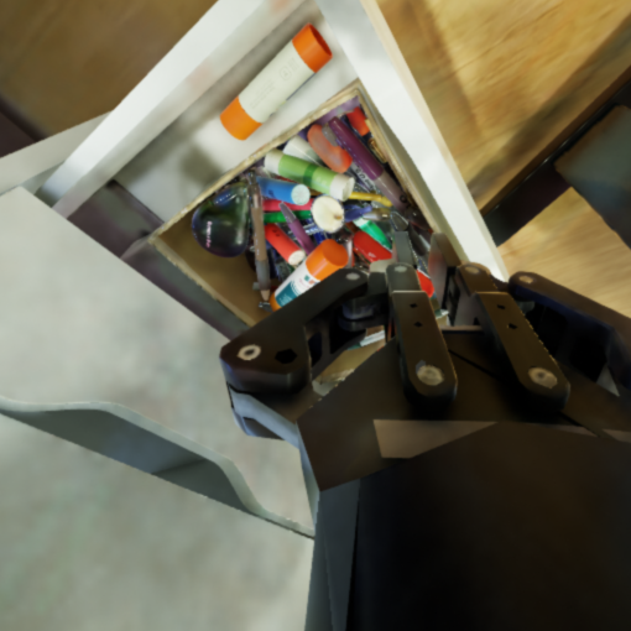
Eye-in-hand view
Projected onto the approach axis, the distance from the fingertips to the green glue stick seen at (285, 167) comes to 12.1 centimeters.
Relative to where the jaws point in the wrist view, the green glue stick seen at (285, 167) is 1.9 centimeters up.
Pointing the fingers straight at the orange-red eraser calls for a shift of 5.9 centimeters to the left and 3.6 centimeters up.
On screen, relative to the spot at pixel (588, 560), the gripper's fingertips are higher.
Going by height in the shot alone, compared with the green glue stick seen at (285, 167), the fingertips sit lower.
